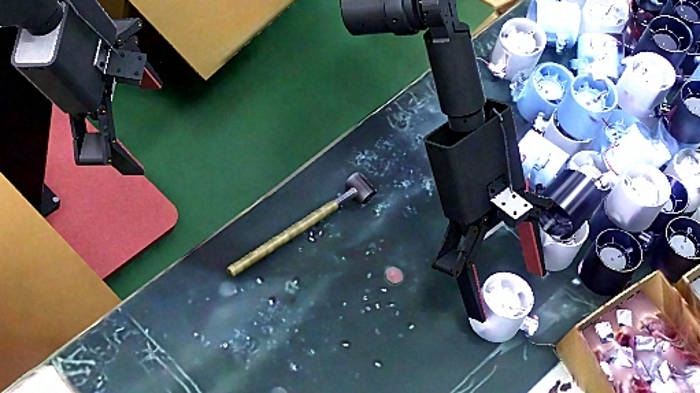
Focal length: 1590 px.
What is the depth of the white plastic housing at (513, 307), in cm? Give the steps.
Real size ≈ 6.9 cm
Endpoints: (511, 338), (517, 275)
Size in pixels = √((517 − 511)² + (338 − 275)²) = 63 px
Distance from the camera = focal length × real size ÷ size in pixels = 1590 × 6.9 ÷ 63 = 174.1 cm
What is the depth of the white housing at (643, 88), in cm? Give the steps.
Real size ≈ 7.8 cm
Endpoints: (639, 117), (650, 52)
Size in pixels = √((650 − 639)² + (117 − 52)²) = 66 px
Distance from the camera = focal length × real size ÷ size in pixels = 1590 × 7.8 ÷ 66 = 187.9 cm
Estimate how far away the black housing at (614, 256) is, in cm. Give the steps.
Real size ≈ 7.7 cm
Endpoints: (591, 290), (630, 234)
Size in pixels = √((630 − 591)² + (290 − 234)²) = 68 px
Distance from the camera = focal length × real size ÷ size in pixels = 1590 × 7.7 ÷ 68 = 180.0 cm
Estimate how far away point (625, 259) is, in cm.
177.8
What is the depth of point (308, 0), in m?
2.903
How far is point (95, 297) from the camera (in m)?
2.022
